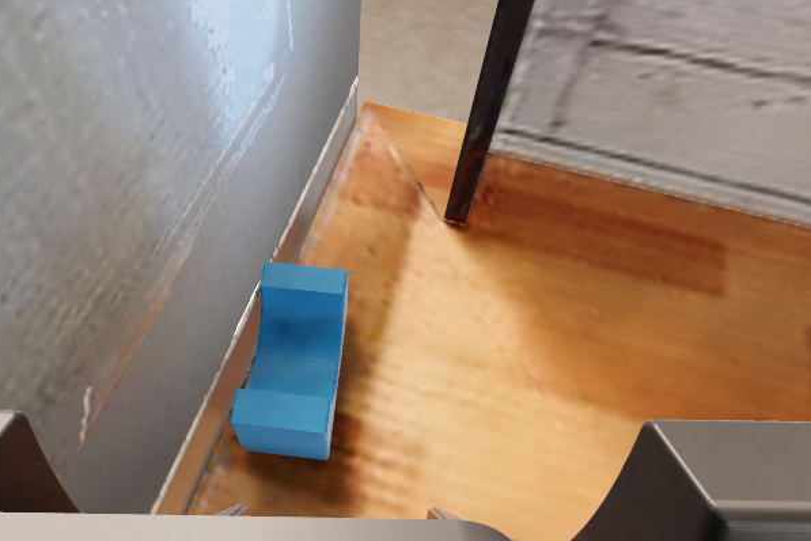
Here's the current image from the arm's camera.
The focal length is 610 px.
**Can I get the width of the blue toy? [centimeters] Format: JSON**
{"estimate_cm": 3.0}

**Next: overall length of the blue toy. [centimeters] Format: JSON**
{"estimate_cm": 6.4}

